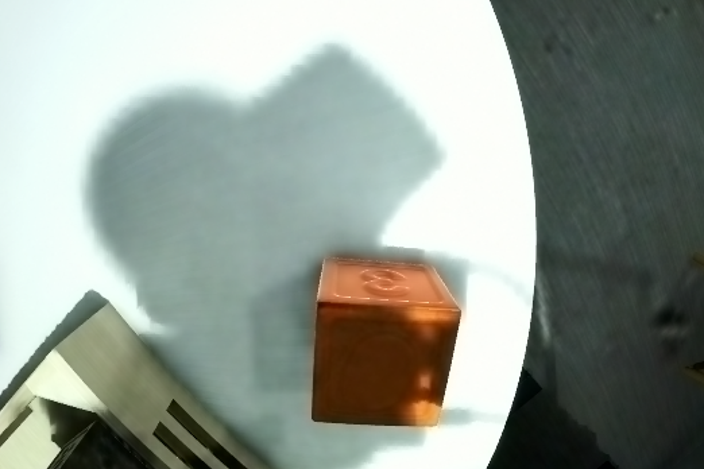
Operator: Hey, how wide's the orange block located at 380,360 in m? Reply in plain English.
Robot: Around 0.052 m across.
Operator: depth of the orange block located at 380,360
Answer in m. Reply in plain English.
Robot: That's 0.150 m.
